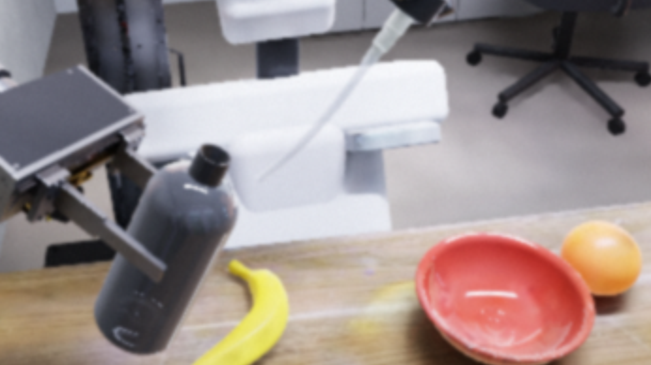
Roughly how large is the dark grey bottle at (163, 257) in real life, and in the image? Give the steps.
Actual size ≈ 17.0 cm
Opposite edges: (119, 347), (220, 146)
Size in pixels = sqrt((220 - 119)^2 + (347 - 146)^2) = 225 px
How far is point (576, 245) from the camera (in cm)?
75.9
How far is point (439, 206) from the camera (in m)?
2.199
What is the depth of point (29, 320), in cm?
78.6
